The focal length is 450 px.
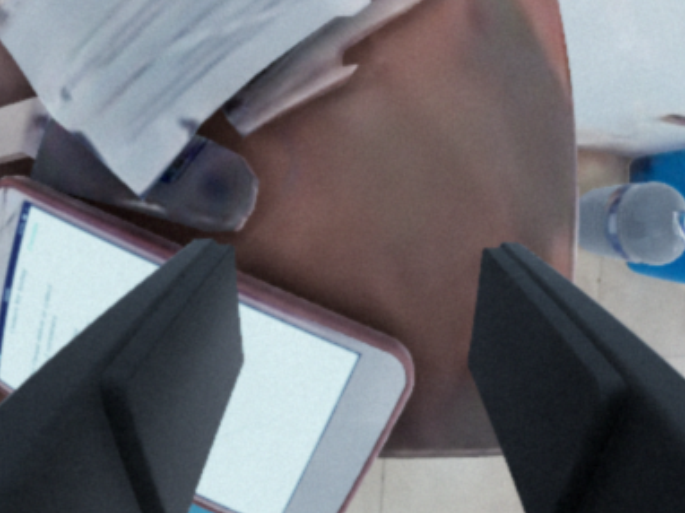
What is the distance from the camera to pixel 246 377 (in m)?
0.122

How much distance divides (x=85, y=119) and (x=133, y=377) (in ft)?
0.371

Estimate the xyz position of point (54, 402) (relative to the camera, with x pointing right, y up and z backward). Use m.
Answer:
(-0.023, -0.011, -0.029)

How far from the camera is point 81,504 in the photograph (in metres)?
0.029

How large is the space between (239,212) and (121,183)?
0.125 feet

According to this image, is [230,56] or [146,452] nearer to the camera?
[146,452]

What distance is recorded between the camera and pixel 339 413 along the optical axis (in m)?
0.121

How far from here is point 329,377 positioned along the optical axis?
12.1 centimetres

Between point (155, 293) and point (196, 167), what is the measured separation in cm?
7.7

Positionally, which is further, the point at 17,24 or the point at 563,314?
the point at 17,24

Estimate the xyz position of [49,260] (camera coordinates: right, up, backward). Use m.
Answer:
(-0.092, 0.000, -0.122)

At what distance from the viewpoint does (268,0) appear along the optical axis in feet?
0.382

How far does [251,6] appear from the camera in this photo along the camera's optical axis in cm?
11.7

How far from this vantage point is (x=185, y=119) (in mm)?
112

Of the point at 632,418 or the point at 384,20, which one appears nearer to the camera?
the point at 632,418

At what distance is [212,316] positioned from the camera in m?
0.060

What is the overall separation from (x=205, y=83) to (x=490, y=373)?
0.100 m
